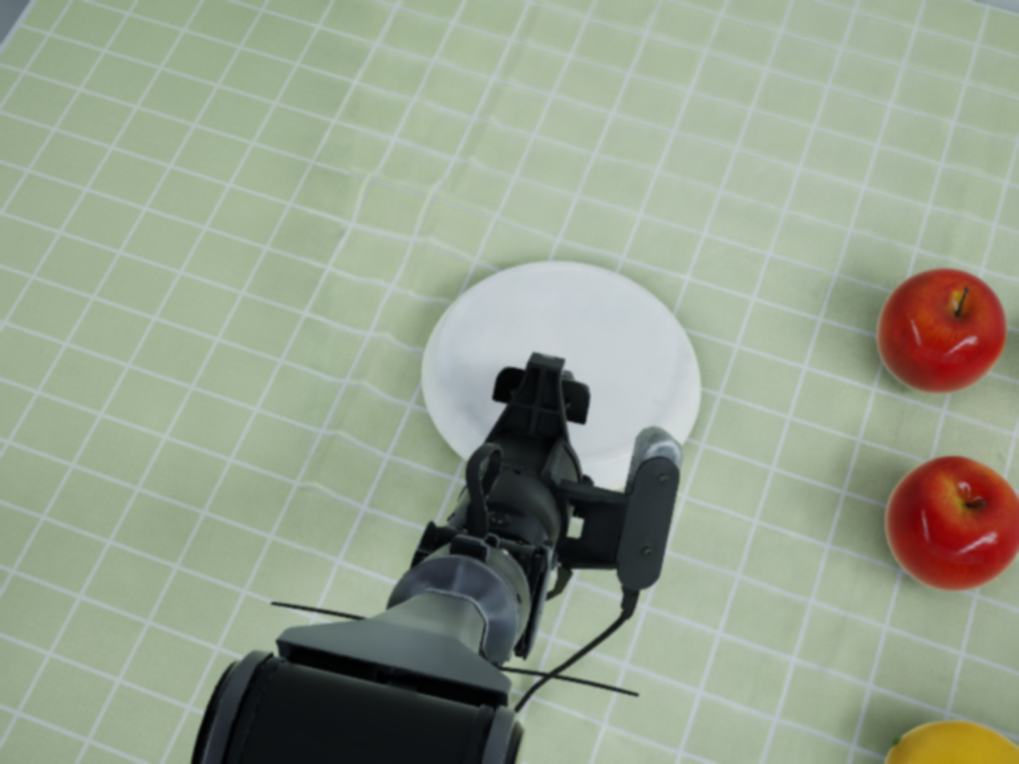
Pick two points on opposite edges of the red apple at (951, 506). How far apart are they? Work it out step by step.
True span ≈ 8.0 cm
Endpoints: (951, 456), (951, 591)
Apparent span = 591 - 456 = 135 px
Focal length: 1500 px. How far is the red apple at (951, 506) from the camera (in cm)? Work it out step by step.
Distance from the camera = focal length · true span / apparent span = 1500 · 8.0 / 135 = 88.9 cm
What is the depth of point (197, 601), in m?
0.931
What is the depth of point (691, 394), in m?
0.964
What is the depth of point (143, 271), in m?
1.044
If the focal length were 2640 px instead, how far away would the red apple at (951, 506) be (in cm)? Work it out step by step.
Distance from the camera = focal length · true span / apparent span = 2640 · 8.0 / 135 = 156.4 cm
